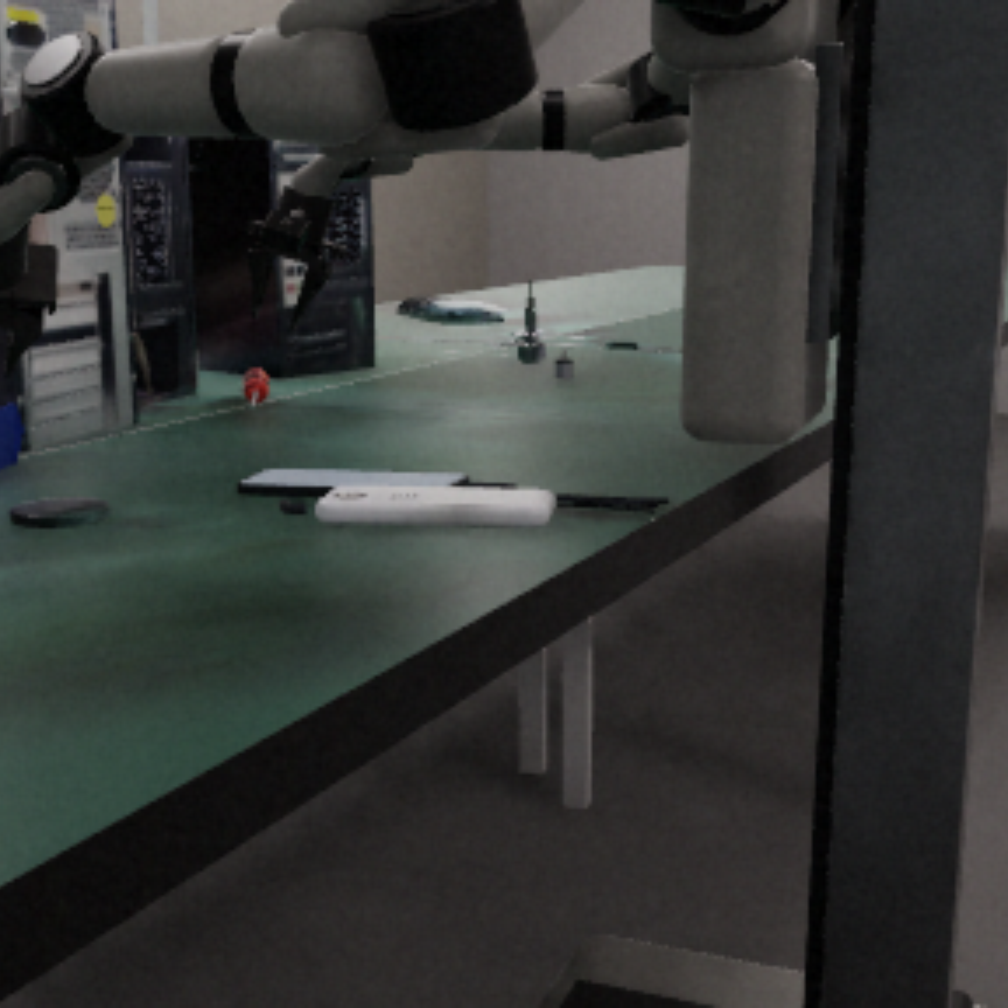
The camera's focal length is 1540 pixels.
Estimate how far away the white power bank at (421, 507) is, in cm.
106.1
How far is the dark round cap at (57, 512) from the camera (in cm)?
104.7
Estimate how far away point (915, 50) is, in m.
1.112
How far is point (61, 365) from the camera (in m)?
1.420
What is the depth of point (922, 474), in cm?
116.7
